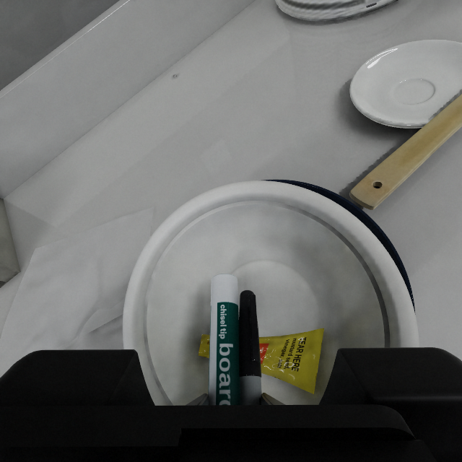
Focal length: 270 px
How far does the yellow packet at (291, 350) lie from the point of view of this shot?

Estimated at 6.8 inches.

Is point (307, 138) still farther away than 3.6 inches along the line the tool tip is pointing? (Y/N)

Y

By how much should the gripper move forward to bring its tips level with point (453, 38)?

About 9.7 inches along the axis.

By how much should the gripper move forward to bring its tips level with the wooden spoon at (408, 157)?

5.1 inches more.

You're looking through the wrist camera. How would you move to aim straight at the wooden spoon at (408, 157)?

Move 5.8 inches right and 4.6 inches up.

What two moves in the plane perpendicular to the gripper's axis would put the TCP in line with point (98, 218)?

Go 6.8 inches left and 1.4 inches up.

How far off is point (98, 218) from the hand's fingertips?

11.4 inches from the fingertips.

